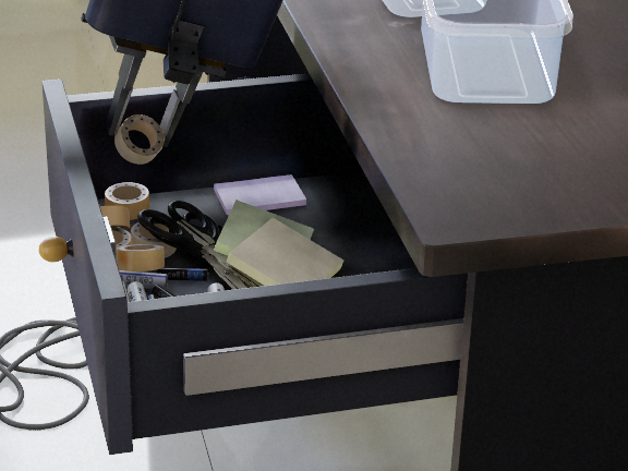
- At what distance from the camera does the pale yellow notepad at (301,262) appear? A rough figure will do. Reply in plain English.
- From where the picture was taken, the pale yellow notepad at (301,262) is about 140 centimeters away.
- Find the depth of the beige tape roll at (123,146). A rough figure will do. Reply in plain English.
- From where the picture was taken, the beige tape roll at (123,146) is about 143 centimeters away.
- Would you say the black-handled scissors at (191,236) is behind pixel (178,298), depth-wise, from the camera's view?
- yes
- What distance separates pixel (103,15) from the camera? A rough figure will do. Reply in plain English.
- In this image, the depth of pixel (103,15) is roughly 136 centimeters.
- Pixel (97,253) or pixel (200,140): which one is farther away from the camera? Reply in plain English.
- In this photo, of pixel (97,253) and pixel (200,140), the more distant one is pixel (200,140).
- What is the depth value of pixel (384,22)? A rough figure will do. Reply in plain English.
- Pixel (384,22) lies at roughly 149 centimeters from the camera.
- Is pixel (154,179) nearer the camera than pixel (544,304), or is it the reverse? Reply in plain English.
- Measured from the camera, the closer of pixel (154,179) and pixel (544,304) is pixel (544,304).
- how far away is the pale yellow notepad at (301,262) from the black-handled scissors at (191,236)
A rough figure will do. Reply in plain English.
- A straight line from the black-handled scissors at (191,236) to the pale yellow notepad at (301,262) would be 10 centimeters long.
